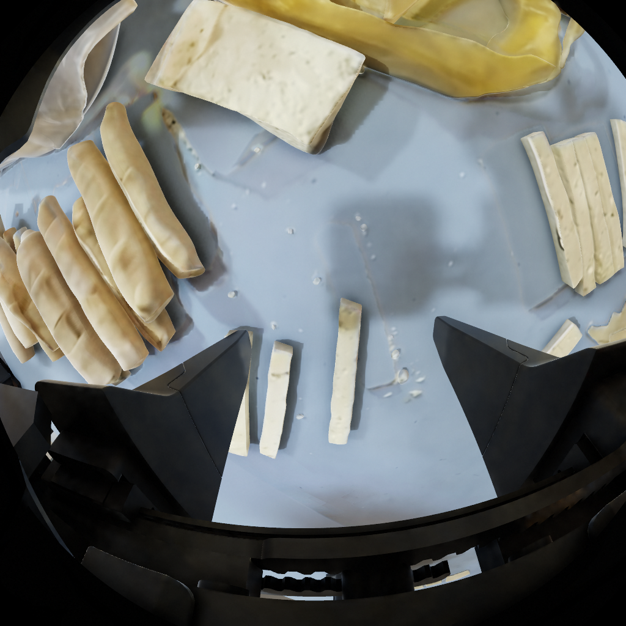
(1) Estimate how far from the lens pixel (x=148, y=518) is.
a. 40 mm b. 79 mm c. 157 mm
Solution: a. 40 mm
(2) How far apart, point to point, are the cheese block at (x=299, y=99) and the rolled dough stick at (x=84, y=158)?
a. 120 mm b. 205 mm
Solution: a. 120 mm
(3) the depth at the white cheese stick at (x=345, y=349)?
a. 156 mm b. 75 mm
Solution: a. 156 mm
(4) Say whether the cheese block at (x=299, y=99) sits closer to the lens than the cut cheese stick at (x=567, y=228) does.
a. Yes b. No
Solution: a. Yes
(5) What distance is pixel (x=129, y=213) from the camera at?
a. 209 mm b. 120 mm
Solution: b. 120 mm
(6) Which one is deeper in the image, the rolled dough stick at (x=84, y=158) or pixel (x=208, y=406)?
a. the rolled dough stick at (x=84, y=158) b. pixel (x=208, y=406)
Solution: a. the rolled dough stick at (x=84, y=158)
